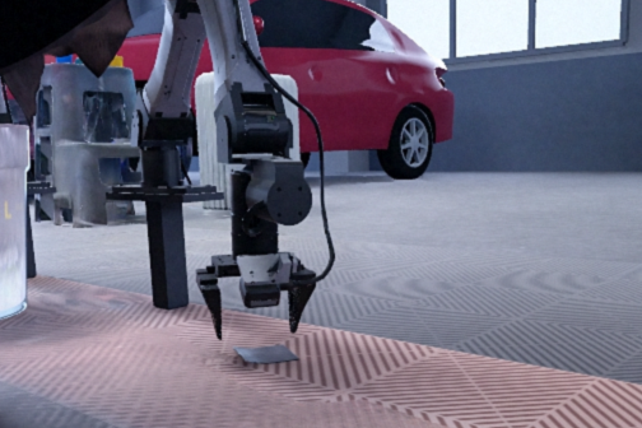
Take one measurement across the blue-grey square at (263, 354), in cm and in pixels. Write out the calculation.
Actual span ≈ 6.8 cm
Edges: (240, 355), (294, 353)
Span in pixels = √((294 - 240)² + (355 - 353)²) = 54 px
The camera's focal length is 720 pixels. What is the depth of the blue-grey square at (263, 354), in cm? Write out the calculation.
Distance = focal length × actual span / span in pixels = 720 × 6.8 / 54 = 90.7 cm
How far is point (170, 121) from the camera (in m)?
1.10
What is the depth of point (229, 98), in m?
0.82
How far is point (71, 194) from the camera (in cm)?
259.2
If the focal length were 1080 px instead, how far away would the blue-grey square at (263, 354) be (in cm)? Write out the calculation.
Distance = focal length × actual span / span in pixels = 1080 × 6.8 / 54 = 136.0 cm
